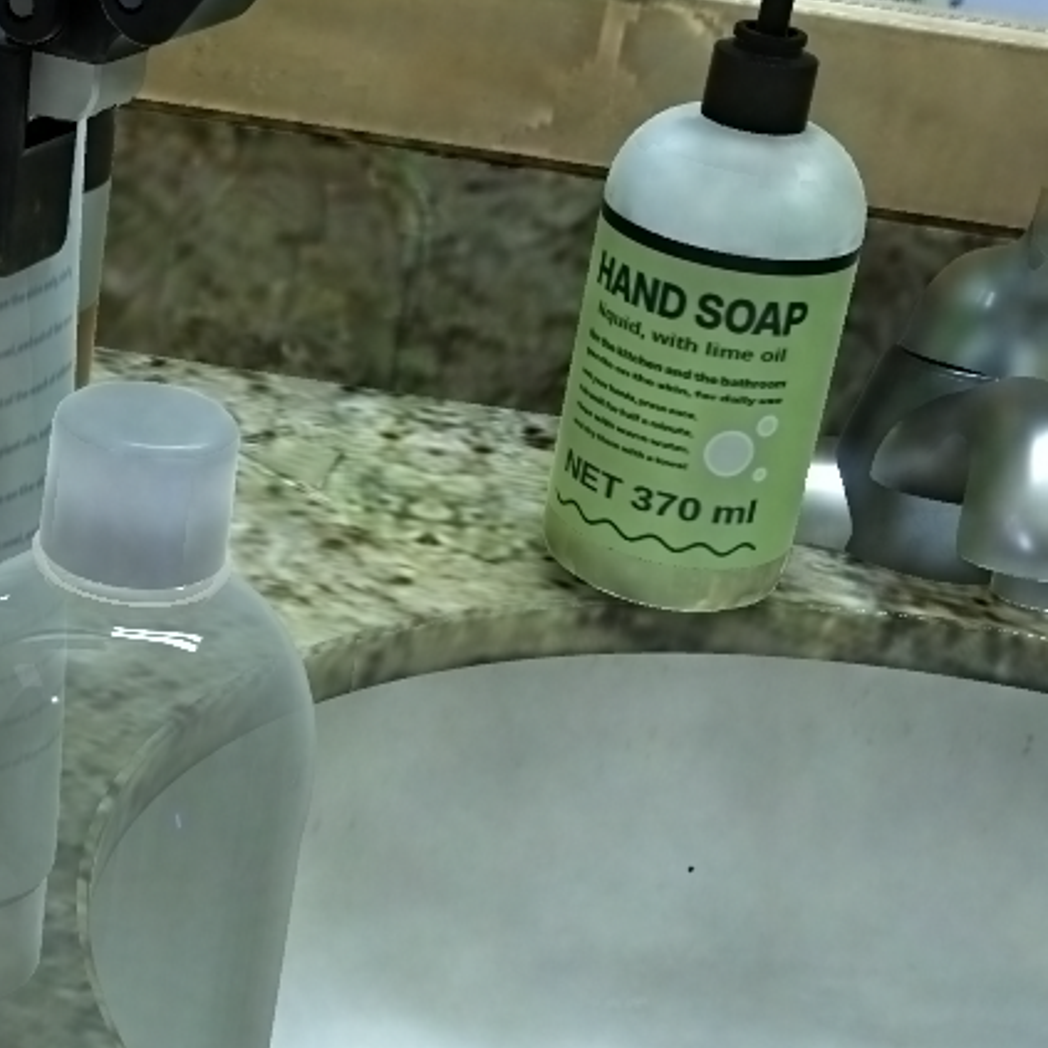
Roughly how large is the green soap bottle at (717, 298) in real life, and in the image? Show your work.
Physical size: about 12.7 cm
Opposite edges: (659, 606), (749, 131)
Size in pixels = sqrt((749 - 659)^2 + (606 - 131)^2) = 483 px
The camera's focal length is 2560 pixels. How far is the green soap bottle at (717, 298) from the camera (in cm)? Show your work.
Distance = focal length * physical size / size in pixels = 2560 * 12.7 / 483 = 67.3 cm
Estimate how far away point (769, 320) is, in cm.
64.4
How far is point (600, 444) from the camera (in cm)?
67.1
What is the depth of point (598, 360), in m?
0.667
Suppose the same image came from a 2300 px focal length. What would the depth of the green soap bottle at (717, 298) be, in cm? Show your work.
Distance = focal length * physical size / size in pixels = 2300 * 12.7 / 483 = 60.5 cm
